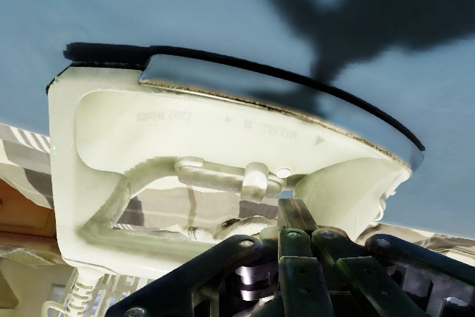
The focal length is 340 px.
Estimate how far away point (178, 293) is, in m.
0.095
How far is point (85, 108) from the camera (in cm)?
19.0
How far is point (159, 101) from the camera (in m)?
0.192
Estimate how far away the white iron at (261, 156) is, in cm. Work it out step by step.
True span ≈ 22.5 cm
Edge pixels: (51, 176), (412, 142)
Span in pixels = √((412 − 51)² + (176 − 142)²) = 363 px
Distance from the camera = focal length × true span ÷ span in pixels = 340 × 22.5 ÷ 363 = 21.1 cm
